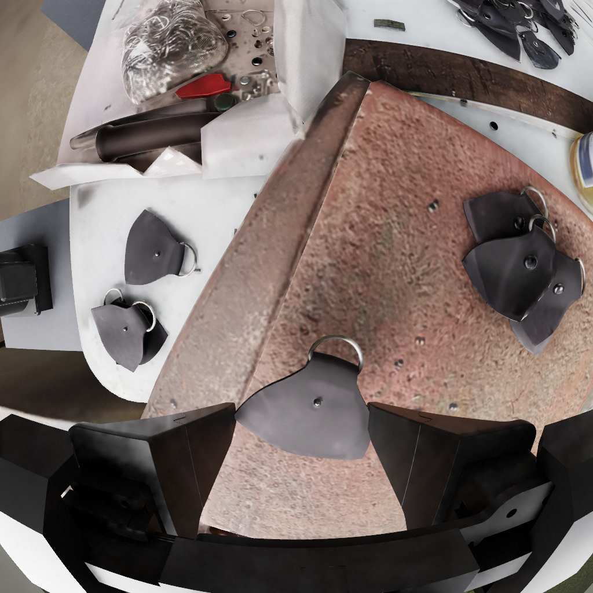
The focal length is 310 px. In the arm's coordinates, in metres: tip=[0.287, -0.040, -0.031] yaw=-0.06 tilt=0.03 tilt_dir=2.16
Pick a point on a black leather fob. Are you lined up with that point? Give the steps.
Black leather fob: at (515, 288)
Going straight down, the gripper lands at: (304, 385)
Offset right in the picture ≈ 0.118 m
Offset up in the picture ≈ 0.056 m
Picture right, in the arm's axes = (cos(yaw), sin(yaw)) = (cos(-0.06), sin(-0.06)) = (0.998, -0.060)
Picture up, in the arm's axes = (-sin(yaw), cos(yaw)) = (0.060, 0.998)
Move = offset right × picture right + offset up × picture up = 0.118 × (0.998, -0.060) + 0.056 × (0.060, 0.998) = (0.121, 0.049) m
Target = tip + move = (0.287, -0.040) + (0.121, 0.049) = (0.408, 0.009) m
Distance to move = √(0.121² + 0.049²) = 0.131 m
Lined up (within 0.02 m)? 0.131 ≥ 0.02, so no
